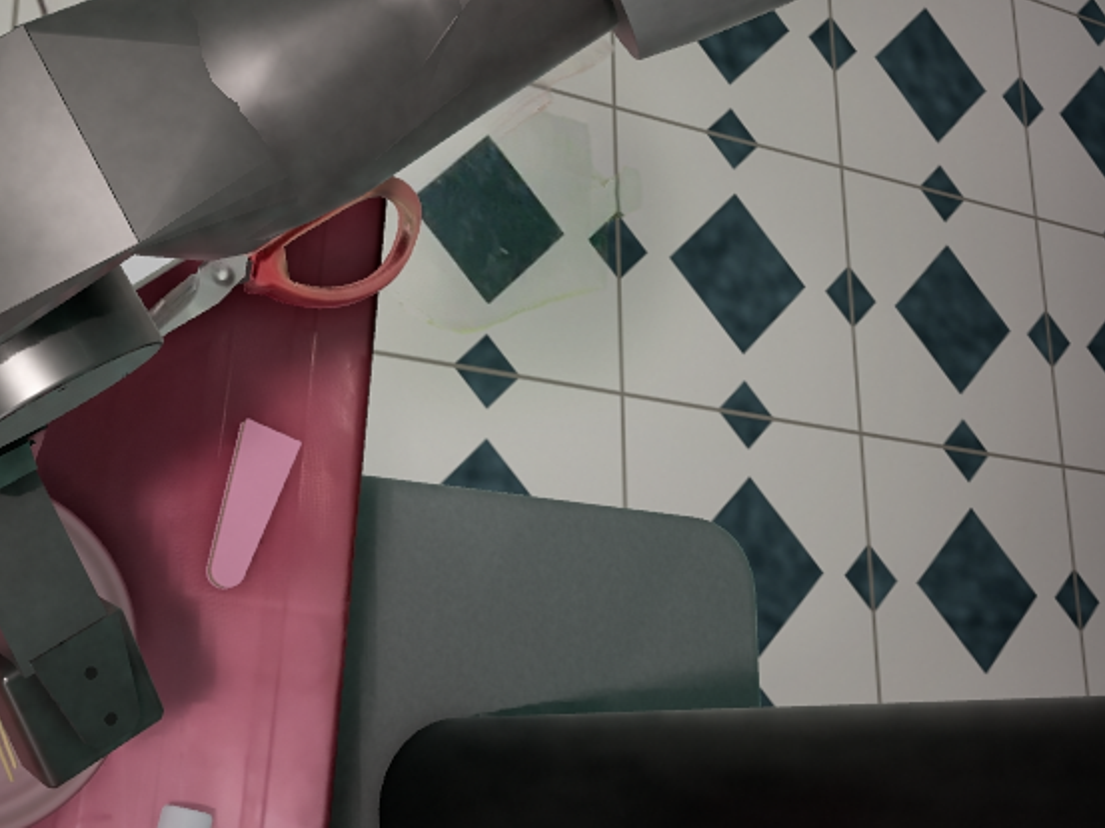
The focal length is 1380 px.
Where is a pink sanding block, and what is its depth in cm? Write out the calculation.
Pixel: (236, 525)
Edge pixels: (208, 579), (272, 430)
Span in pixels = sqrt((272 - 208)^2 + (579 - 430)^2) = 162 px
True span ≈ 7.8 cm
Distance from the camera = focal length * true span / span in pixels = 1380 * 7.8 / 162 = 66.4 cm
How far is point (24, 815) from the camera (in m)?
0.579
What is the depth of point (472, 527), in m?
1.041
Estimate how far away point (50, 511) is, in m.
0.434
